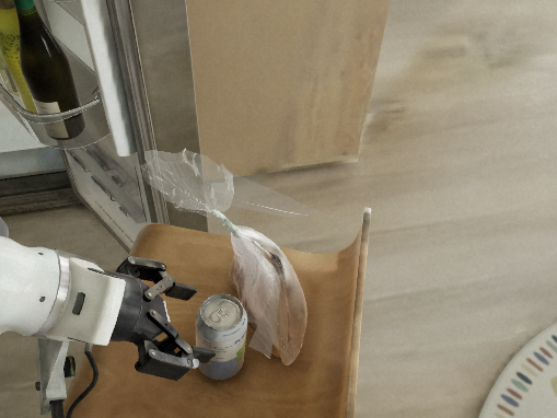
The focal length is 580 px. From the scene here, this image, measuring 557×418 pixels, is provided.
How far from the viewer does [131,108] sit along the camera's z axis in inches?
38.48

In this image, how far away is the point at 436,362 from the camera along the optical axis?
1.47 metres

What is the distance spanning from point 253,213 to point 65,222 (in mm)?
555

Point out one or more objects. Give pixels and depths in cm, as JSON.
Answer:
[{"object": "dark green bottle", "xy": [41, 73], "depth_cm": 91.1}, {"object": "plastic bag", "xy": [283, 327], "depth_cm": 77.9}, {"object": "drink can", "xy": [222, 332], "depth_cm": 71.3}]

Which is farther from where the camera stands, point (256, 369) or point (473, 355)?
point (473, 355)

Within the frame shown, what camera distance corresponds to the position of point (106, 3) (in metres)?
0.85

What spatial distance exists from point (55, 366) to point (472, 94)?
1966 mm

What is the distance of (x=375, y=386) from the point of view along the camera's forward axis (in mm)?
1418

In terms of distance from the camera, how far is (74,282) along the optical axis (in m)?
0.56

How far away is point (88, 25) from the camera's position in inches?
33.51

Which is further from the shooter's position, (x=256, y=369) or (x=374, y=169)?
(x=374, y=169)

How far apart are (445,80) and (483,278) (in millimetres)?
933

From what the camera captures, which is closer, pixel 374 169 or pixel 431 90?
pixel 374 169

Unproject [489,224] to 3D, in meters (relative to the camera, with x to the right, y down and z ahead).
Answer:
(0.642, 0.048, 1.779)

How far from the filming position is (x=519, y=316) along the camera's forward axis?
1565mm

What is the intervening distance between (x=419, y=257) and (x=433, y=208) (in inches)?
8.14

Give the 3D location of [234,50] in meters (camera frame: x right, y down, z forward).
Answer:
(-0.113, -0.408, 1.509)

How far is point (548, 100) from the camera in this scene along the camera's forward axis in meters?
2.21
